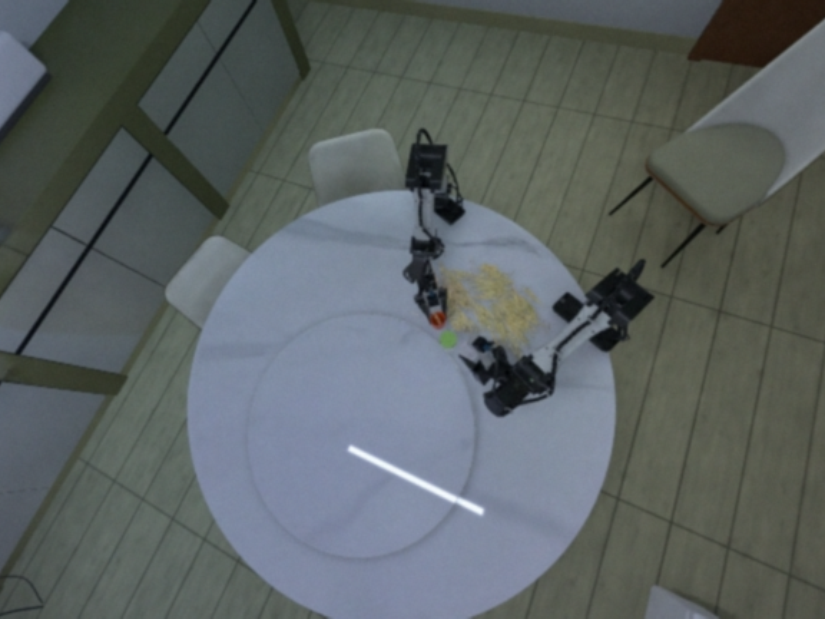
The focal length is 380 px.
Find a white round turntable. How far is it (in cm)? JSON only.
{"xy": [373, 462], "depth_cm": 111.5}
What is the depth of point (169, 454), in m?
2.04
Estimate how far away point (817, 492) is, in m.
1.54
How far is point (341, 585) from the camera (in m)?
1.06
